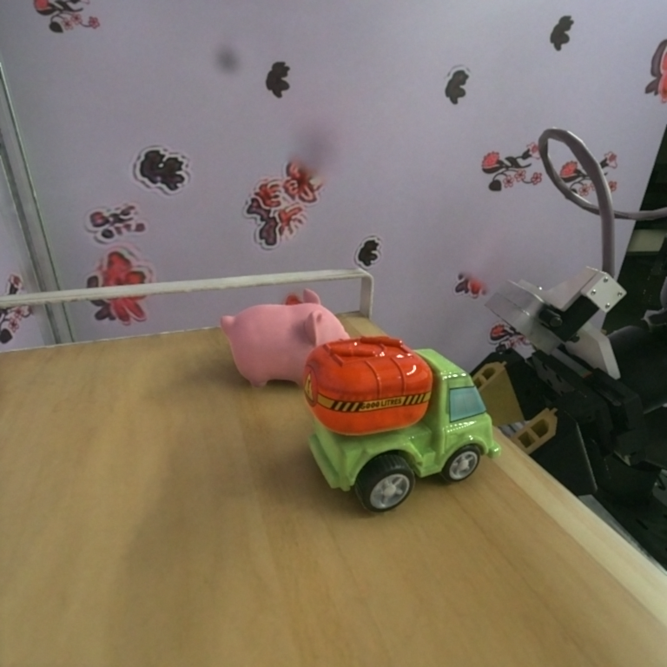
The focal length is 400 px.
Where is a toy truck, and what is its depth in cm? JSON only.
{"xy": [361, 387], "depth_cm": 8.5}
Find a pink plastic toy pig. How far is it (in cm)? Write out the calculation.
Position in the image: (268, 335)
Edges: (234, 360), (342, 324)
Size in the image = √((342 - 234)² + (360 - 324)²) = 114 px
Real size ≈ 4.1 cm
Distance = focal length · real size / size in the image = 400 · 4.1 / 114 = 14.4 cm
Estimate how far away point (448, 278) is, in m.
0.718
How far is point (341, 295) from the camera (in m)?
0.694
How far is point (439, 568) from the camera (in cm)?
8.3
